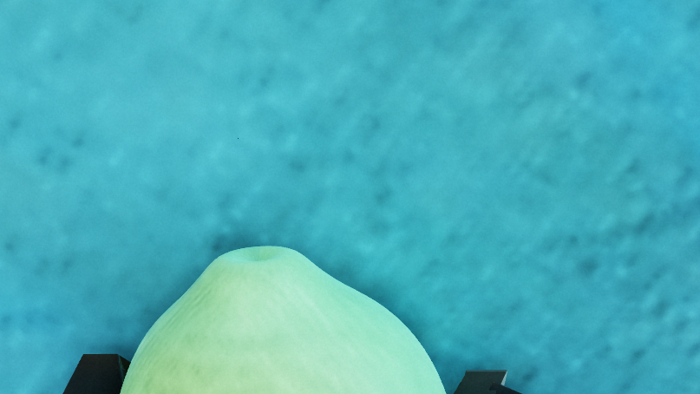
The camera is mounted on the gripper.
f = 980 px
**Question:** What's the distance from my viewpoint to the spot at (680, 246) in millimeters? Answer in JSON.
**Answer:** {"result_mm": 130}

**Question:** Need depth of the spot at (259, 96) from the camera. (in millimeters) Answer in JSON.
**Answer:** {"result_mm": 127}

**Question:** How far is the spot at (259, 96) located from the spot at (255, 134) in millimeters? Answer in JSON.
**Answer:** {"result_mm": 5}

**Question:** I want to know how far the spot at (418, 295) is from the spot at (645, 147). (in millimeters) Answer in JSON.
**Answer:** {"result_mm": 36}

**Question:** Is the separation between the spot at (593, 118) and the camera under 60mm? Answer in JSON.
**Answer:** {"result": false}

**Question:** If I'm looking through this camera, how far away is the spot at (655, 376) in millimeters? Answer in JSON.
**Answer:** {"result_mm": 136}

